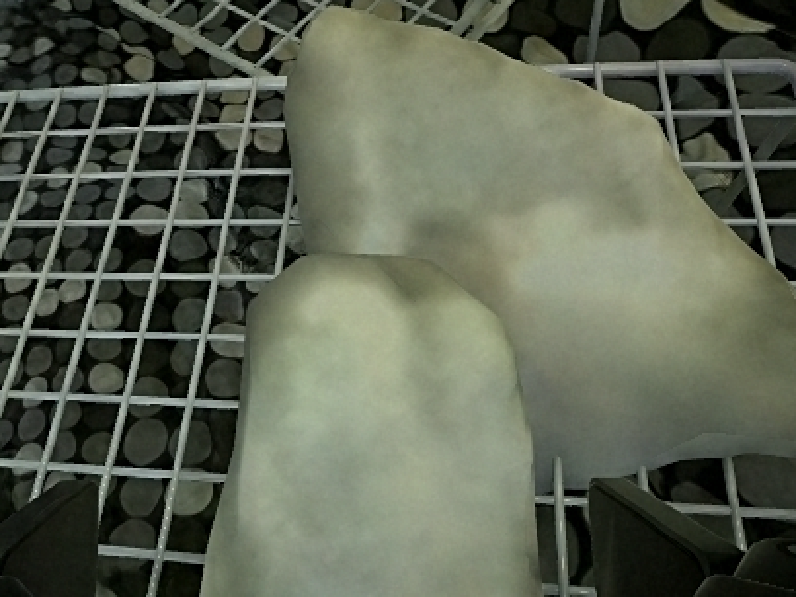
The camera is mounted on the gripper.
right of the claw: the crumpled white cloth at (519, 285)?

yes

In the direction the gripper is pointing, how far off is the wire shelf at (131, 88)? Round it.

approximately 21 cm

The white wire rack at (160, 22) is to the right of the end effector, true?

no

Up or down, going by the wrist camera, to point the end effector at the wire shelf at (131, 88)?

up

